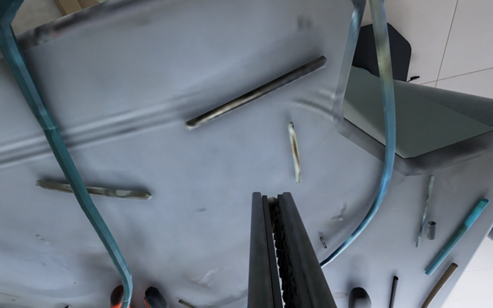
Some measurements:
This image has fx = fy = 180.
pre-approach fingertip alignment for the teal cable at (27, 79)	111 millimeters to the left / 57 millimeters up.
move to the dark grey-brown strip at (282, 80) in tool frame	5 millimeters to the right / 57 millimeters up / 26 millimeters forward.
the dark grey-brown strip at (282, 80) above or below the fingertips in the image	Above.
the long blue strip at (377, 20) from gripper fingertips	92 millimeters.
